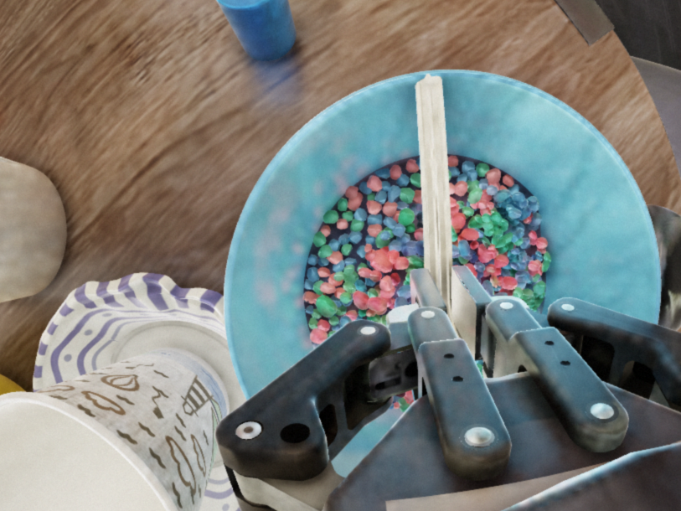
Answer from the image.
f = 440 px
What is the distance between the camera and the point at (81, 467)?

6.4 in.

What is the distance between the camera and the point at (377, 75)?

8.3 in.

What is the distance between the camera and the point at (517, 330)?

4.3 in.

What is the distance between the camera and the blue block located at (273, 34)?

7.2 in.

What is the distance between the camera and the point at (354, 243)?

7.7 in.

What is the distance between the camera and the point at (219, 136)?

8.4 in.

